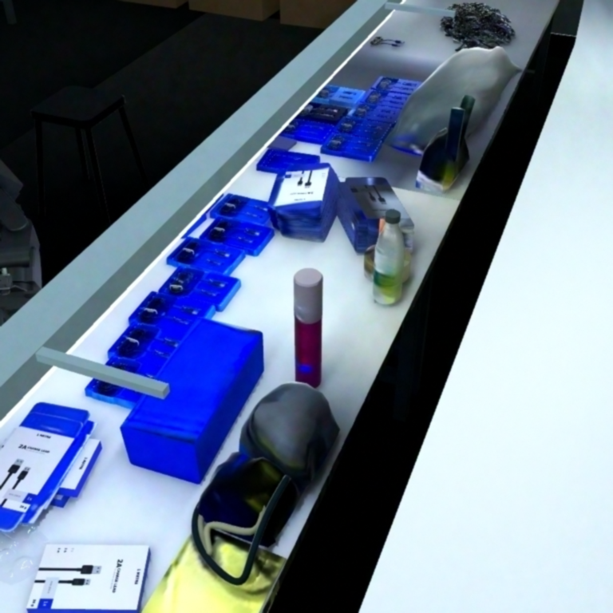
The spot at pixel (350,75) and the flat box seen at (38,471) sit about 1.8m from each other.
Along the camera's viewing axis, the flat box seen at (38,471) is 1.2m out.
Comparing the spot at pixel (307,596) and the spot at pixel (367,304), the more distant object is the spot at pixel (307,596).
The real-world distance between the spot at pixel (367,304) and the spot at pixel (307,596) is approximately 0.8m.
